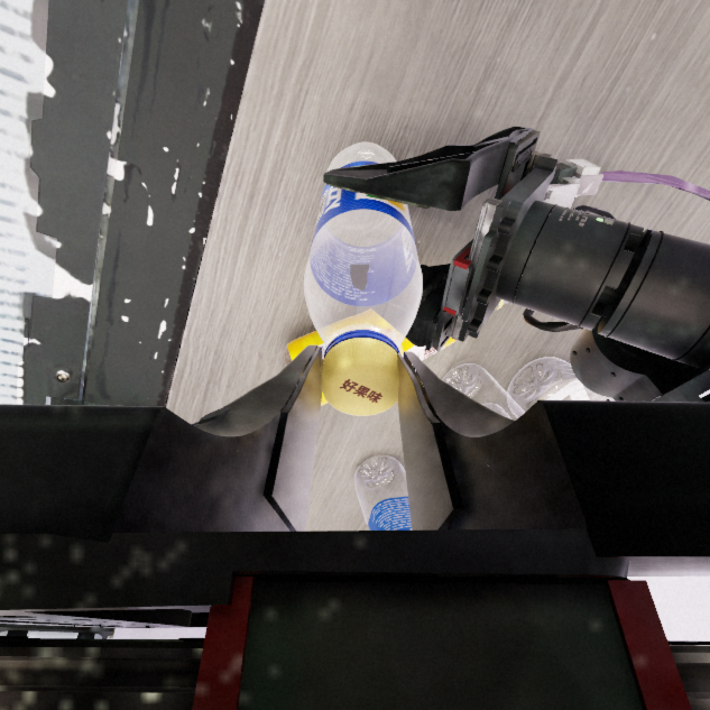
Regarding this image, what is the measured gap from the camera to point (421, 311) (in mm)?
241

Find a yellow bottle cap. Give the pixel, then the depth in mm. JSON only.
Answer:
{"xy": [357, 366], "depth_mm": 137}

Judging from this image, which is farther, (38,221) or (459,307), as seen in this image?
(38,221)

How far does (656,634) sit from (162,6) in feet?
1.107

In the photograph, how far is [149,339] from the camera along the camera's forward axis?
34.6 cm

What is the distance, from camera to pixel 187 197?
0.297 metres

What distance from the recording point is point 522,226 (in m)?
0.210

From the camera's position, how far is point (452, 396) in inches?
3.80

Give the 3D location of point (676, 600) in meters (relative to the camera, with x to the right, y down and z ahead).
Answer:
(0.481, 0.367, 0.605)

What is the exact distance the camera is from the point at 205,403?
399mm

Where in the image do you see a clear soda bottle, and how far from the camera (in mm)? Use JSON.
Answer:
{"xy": [349, 232], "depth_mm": 178}

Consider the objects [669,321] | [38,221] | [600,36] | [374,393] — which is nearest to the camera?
[374,393]

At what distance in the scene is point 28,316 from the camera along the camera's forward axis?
30.9 cm

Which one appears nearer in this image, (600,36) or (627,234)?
(627,234)

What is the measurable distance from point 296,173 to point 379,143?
0.069 meters

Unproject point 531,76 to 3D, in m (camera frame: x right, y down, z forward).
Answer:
(0.138, -0.218, 0.317)

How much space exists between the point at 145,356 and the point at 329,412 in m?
0.192

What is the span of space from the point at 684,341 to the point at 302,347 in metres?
0.256

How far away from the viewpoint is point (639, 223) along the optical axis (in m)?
0.422
